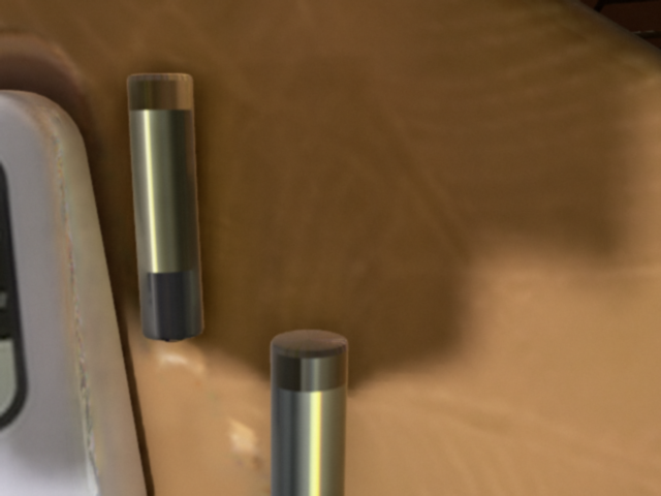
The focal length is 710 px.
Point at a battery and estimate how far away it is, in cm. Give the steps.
Position in the image: (293, 427)
Edge pixels: (270, 412), (346, 412)
Size in pixels = 346 - 270 = 76 px
Actual size ≈ 1.0 cm
Depth = focal length · actual size / size in pixels = 710 · 1.0 / 76 = 9.3 cm
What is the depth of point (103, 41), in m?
0.119
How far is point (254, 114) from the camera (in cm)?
12.0
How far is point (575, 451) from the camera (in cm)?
12.7
